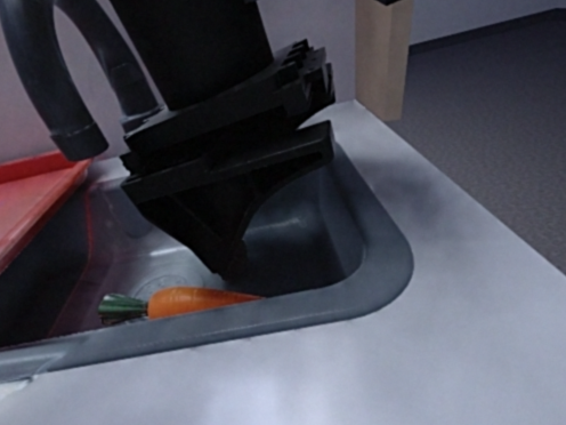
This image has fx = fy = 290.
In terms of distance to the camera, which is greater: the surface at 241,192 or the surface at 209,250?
the surface at 209,250
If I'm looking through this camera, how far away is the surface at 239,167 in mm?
123 mm
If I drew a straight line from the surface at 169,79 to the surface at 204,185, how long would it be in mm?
48 mm
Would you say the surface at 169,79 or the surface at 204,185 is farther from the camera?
the surface at 204,185
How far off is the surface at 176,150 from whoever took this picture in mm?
157 mm
